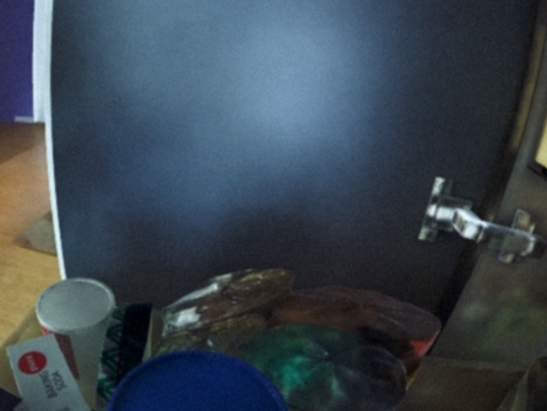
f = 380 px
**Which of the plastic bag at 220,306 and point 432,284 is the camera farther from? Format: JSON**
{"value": "point 432,284"}

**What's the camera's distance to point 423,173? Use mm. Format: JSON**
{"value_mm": 299}

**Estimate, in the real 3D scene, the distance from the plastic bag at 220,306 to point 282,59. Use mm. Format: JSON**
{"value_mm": 187}

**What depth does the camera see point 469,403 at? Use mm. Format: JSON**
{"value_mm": 349}

